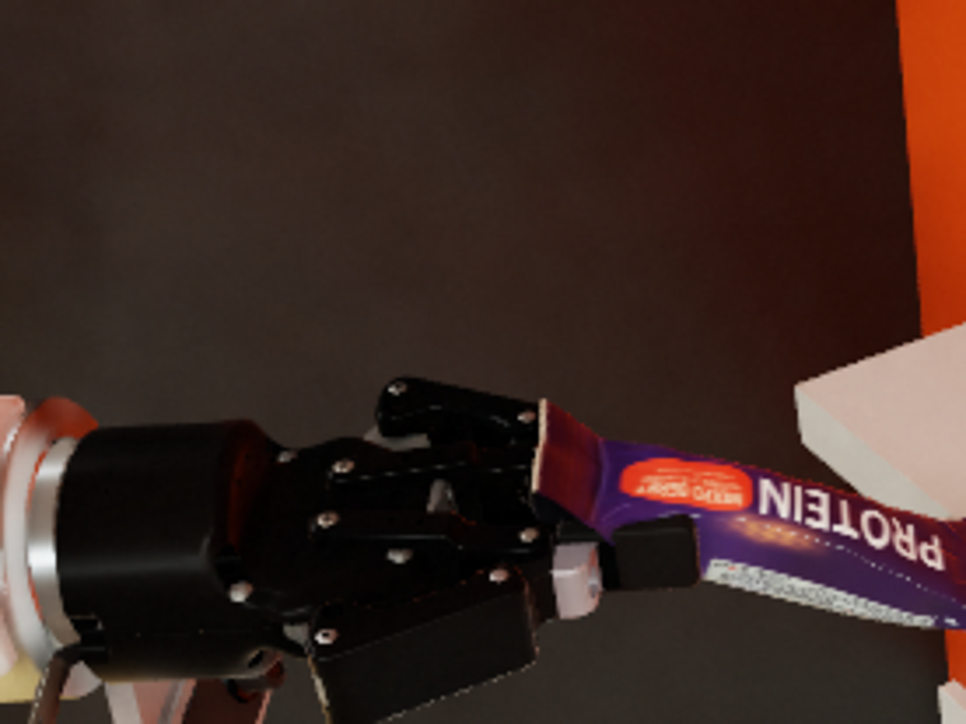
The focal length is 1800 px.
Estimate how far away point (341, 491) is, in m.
0.52
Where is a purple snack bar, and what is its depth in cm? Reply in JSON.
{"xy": [897, 575], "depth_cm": 49.5}
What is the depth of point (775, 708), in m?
1.06
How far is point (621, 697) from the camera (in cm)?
99.7
